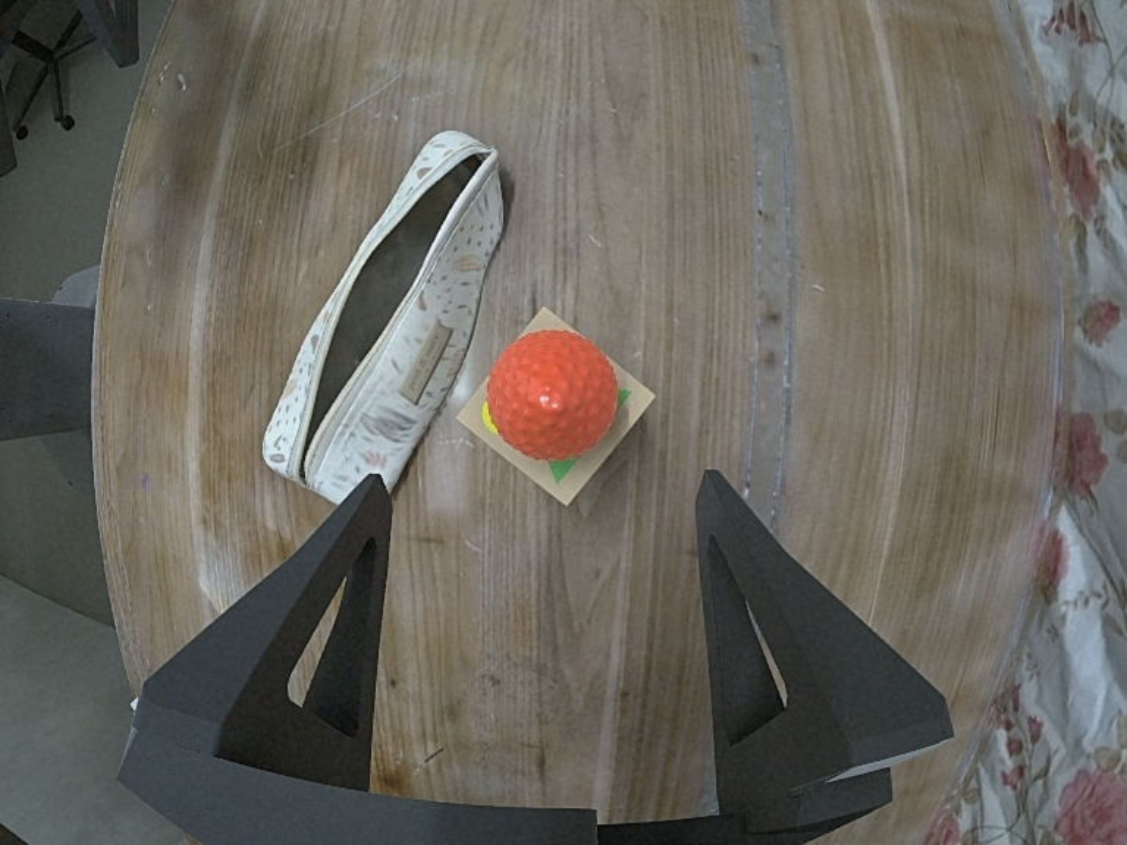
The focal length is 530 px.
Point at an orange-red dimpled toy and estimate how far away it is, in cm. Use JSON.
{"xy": [545, 407], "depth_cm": 12.9}
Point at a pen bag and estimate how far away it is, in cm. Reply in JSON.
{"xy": [436, 282], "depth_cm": 24.5}
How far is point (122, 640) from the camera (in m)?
0.302
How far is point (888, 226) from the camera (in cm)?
27.8
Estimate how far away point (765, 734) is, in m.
0.078
